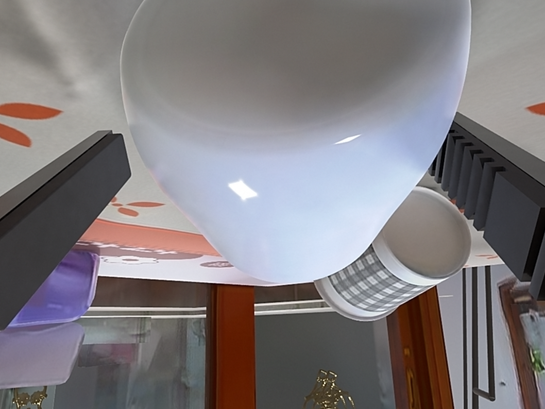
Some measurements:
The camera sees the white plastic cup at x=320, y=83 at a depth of 57 mm.
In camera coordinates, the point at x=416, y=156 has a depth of 66 mm.
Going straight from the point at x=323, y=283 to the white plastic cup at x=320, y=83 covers 235 mm.
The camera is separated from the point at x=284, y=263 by 106 mm.
